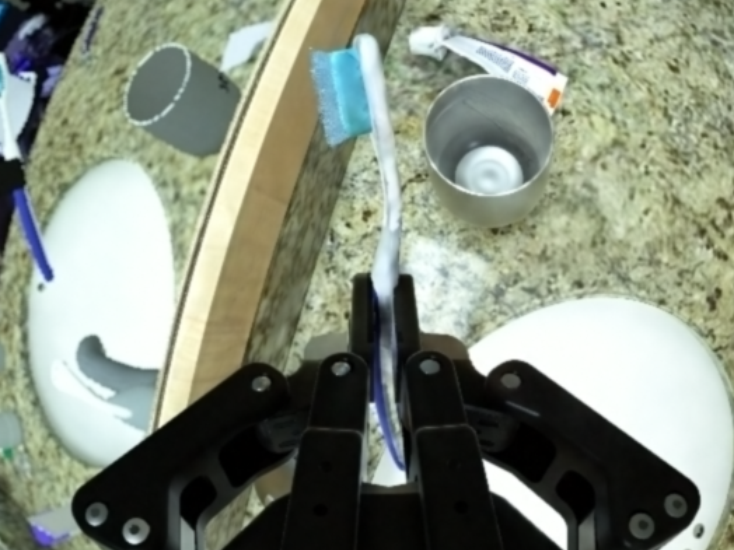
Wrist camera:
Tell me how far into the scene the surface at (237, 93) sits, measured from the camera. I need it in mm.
226
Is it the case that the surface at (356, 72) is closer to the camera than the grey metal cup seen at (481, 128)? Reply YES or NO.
YES
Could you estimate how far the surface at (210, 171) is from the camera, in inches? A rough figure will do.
9
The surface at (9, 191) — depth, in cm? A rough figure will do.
12
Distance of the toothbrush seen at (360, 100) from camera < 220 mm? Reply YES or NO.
YES
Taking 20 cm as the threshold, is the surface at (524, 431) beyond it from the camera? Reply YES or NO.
NO
